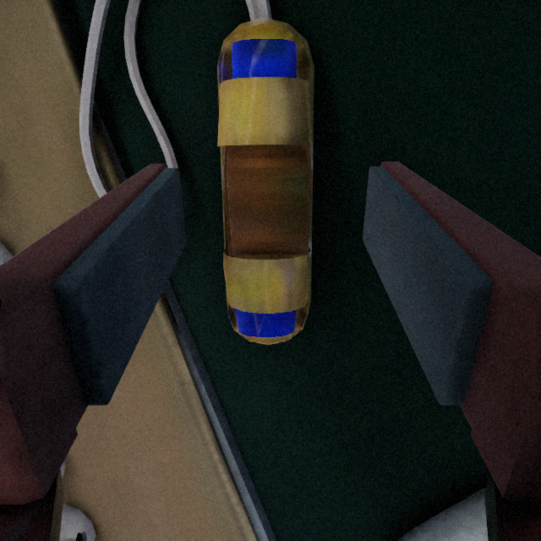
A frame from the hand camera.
> The spot at pixel [430, 225] or the spot at pixel [2, 25], which one's closer?
the spot at pixel [430, 225]
> 30 centimetres: is the spot at pixel [113, 178] farther than that from the camera? Yes or no?
no
> What's the z-distance of the spot at pixel [386, 46] from the camera? No need to be exact. Say it as you would aloud.
thirteen centimetres
> Depth to the spot at pixel [189, 260], please. No need to be exact. Say it as you would aloud.
fifteen centimetres
> Range to the spot at pixel [350, 121]? No need to be exact. Say it as you would aloud.
fourteen centimetres
> Determine whether the spot at pixel [230, 400] is located at a distance greater than 9 centimetres from the camera. Yes or no?
yes
> Roughly how far is the spot at pixel [2, 25] from the spot at pixel [350, 121] in the actual scene? No need to be exact. Say it as you would aloud.
ten centimetres
